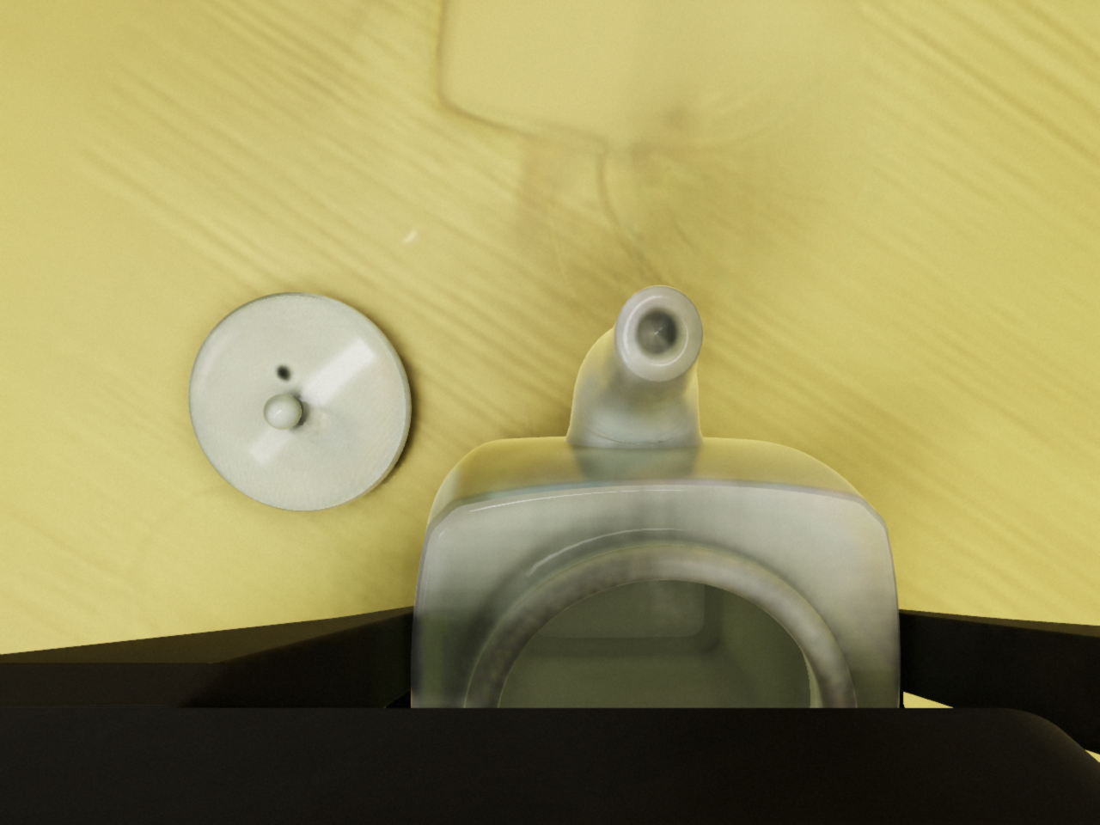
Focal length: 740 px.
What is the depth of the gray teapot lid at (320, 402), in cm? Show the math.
True size ≈ 5.5 cm
Endpoints: (188, 402), (410, 402)
Size in pixels = 410 − 188 = 222 px
Depth = focal length × true size ÷ size in pixels = 740 × 5.5 ÷ 222 = 18.3 cm
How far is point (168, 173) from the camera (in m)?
0.187
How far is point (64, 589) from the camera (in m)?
0.205
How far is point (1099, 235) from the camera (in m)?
0.187
